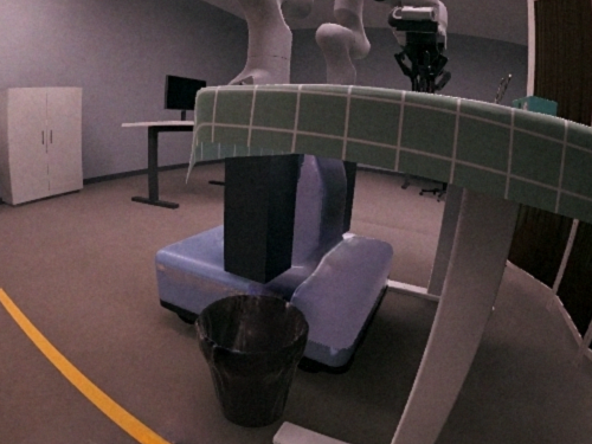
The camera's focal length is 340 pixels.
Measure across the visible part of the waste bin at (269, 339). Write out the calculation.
Physical size: about 20.4 cm
Edges: (206, 361), (299, 361)
Size in the image = 299 - 206 = 93 px
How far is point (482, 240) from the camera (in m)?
0.41
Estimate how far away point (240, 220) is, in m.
0.86
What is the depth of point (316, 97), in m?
0.28
